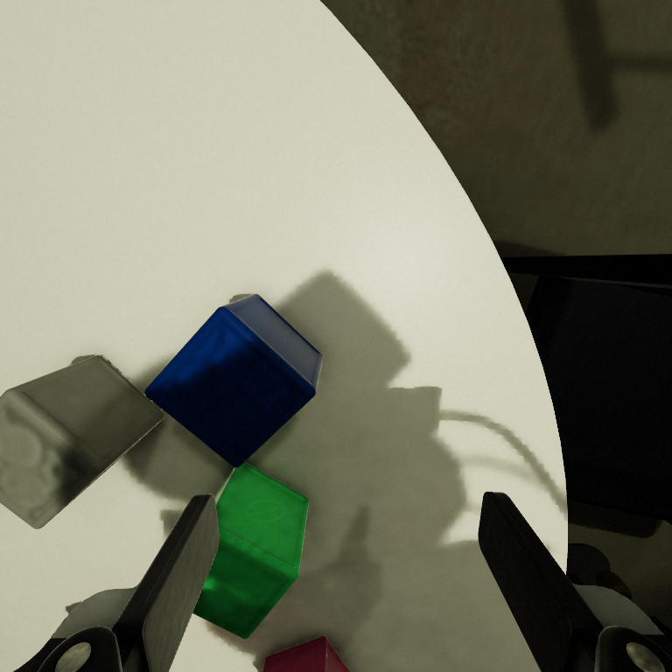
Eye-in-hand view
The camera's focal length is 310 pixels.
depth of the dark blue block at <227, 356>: 5 inches
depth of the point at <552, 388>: 26 inches
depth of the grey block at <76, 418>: 6 inches
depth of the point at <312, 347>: 7 inches
